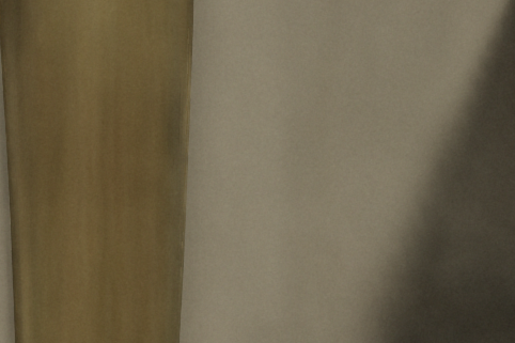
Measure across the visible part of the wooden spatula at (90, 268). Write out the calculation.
True size ≈ 2.4 cm
Edges: (12, 268), (183, 268)
Apparent size = 183 - 12 = 171 px
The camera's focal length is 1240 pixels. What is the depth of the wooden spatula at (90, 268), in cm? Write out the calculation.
Distance from the camera = focal length · true size / apparent size = 1240 · 2.4 / 171 = 17.4 cm
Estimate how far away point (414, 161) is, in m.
0.208
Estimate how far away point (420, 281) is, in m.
0.212
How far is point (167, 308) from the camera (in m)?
0.172
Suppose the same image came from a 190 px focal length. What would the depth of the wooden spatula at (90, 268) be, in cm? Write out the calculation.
Distance from the camera = focal length · true size / apparent size = 190 · 2.4 / 171 = 2.7 cm
